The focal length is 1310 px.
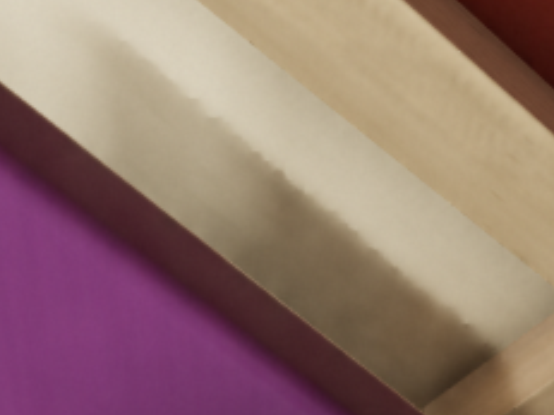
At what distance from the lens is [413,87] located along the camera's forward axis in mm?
107

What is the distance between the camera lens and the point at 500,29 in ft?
0.388

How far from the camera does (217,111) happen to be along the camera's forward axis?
117mm

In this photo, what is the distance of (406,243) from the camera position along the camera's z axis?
12.6 centimetres

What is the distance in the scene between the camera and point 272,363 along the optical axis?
9.3 cm

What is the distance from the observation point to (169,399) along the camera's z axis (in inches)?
3.71

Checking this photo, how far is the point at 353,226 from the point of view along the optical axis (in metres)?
0.125

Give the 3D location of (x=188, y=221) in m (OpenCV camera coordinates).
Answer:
(-0.008, 0.001, 0.124)

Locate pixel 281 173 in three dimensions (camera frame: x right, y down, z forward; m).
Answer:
(0.000, -0.003, 0.121)

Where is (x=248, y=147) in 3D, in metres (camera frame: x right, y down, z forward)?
(-0.003, -0.005, 0.119)

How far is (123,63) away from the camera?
0.373 ft

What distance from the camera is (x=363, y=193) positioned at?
123mm
